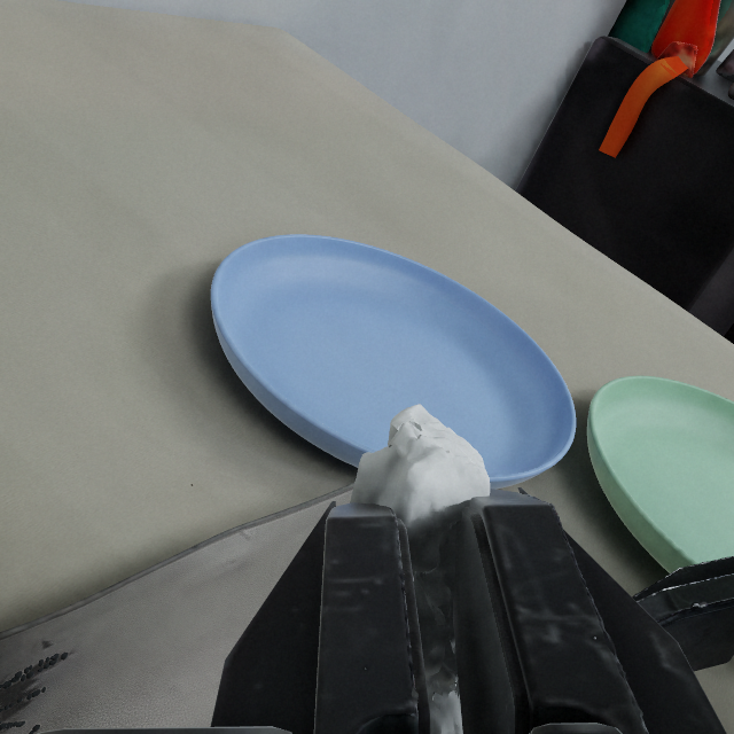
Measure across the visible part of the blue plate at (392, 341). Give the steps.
Real span ≈ 18.9 cm
Opposite edges: (213, 277), (565, 453)
Span in the image = √((565 - 213)² + (453 - 277)²) = 394 px
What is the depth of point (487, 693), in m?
0.066
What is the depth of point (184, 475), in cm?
32.9
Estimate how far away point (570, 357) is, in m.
0.542
